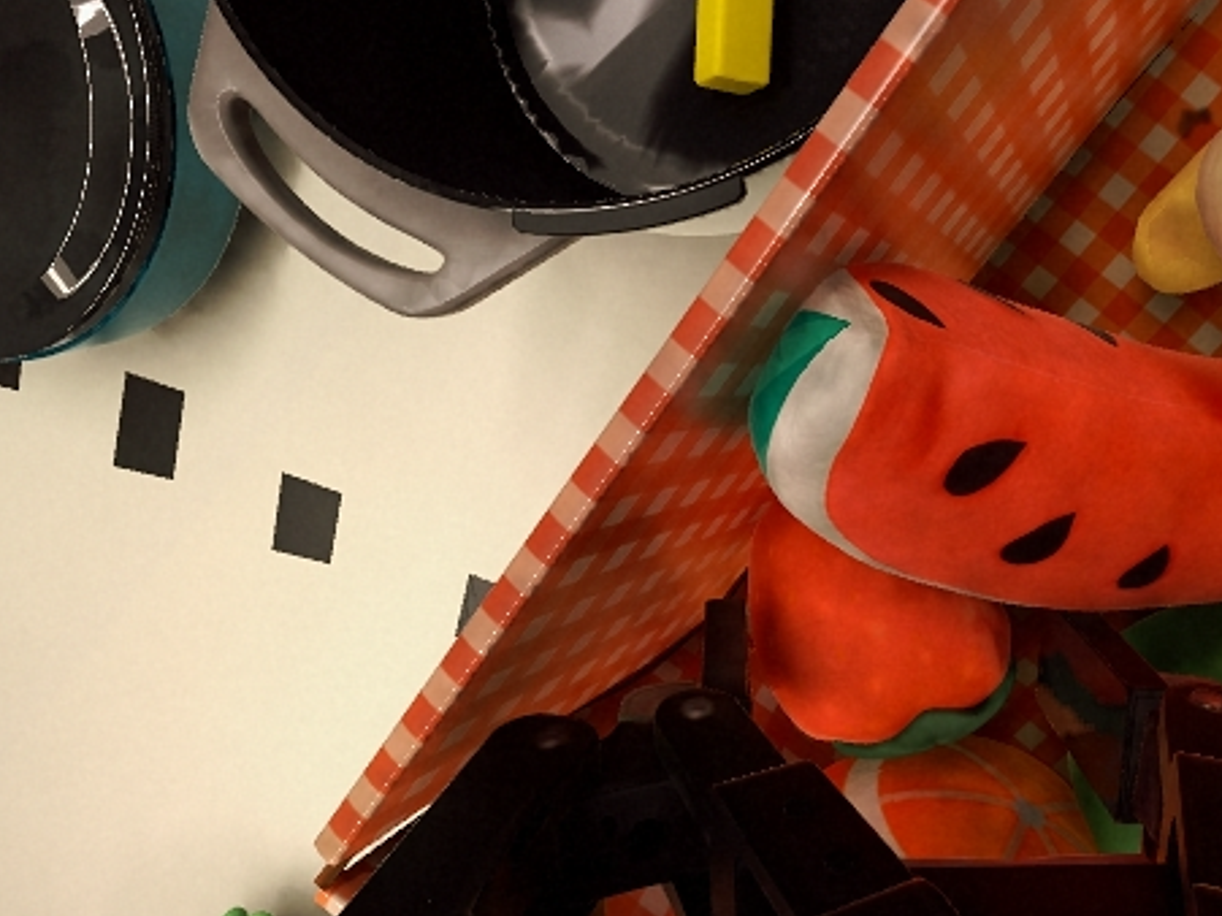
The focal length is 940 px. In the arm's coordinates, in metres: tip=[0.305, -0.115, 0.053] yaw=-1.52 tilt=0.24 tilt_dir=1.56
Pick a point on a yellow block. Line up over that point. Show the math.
Yellow block: at (749, 12)
Where the gripper would land: (898, 580)
Error right in the picture ≈ -0.029 m
Error up in the picture ≈ 0.112 m
Picture right, in the arm's axes = (cos(yaw), sin(yaw)) = (cos(-1.52), sin(-1.52)) = (0.051, -0.999)
Picture up, in the arm's axes = (-sin(yaw), cos(yaw)) = (0.999, 0.051)
Move = error right * picture right + error up * picture up = -0.029 * (0.051, -0.999) + 0.112 * (0.999, 0.051) = (0.110, 0.035) m
Target = tip + move = (0.305, -0.115) + (0.110, 0.035) = (0.415, -0.080) m
Length of the move = sqrt(0.110^2 + 0.035^2) = 0.115 m
Lined up before the move (within 0.02 m)? 0.115 >= 0.02, so no
